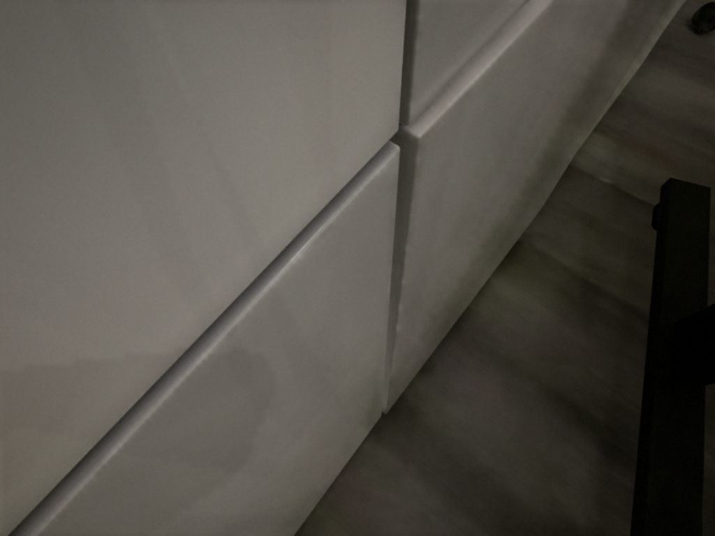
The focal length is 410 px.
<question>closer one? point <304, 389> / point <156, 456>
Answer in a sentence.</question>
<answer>Comparing how far point <304, 389> and point <156, 456> are from the camera, the nearer is point <156, 456>.</answer>
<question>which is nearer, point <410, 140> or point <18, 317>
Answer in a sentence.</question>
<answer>Between point <410, 140> and point <18, 317>, the one more in the foreground is point <18, 317>.</answer>
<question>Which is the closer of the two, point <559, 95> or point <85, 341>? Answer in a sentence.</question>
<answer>Between point <559, 95> and point <85, 341>, the lens is nearest to point <85, 341>.</answer>
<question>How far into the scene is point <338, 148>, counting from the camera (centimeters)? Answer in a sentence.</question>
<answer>As far as I can tell, point <338, 148> is 7.3 cm from the camera.</answer>
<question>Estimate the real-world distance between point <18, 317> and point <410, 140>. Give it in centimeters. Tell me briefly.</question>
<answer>Straight-line distance, point <18, 317> to point <410, 140>: 8.0 cm.</answer>
